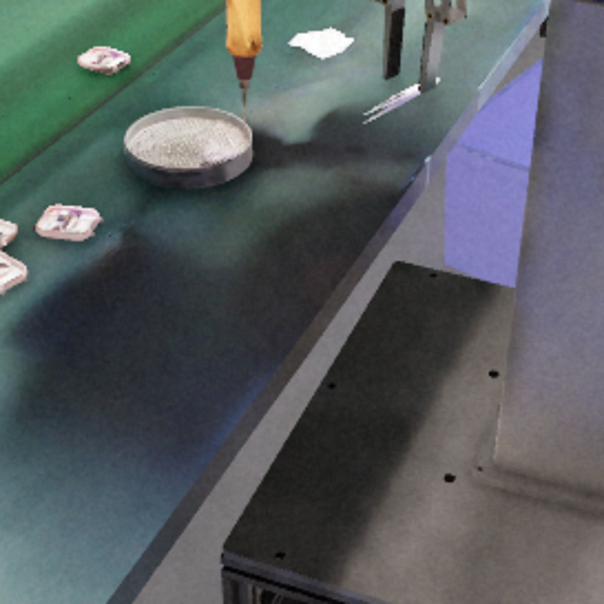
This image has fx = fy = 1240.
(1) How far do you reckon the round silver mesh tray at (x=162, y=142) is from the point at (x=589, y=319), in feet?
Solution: approximately 1.5 feet
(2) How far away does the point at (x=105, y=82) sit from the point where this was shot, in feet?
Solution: approximately 4.2 feet
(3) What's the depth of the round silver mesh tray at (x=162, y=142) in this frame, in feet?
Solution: approximately 3.8 feet
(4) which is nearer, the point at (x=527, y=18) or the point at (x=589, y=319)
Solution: the point at (x=589, y=319)
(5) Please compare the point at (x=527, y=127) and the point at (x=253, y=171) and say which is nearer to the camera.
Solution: the point at (x=253, y=171)
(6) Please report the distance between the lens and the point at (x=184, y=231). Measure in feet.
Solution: approximately 3.5 feet
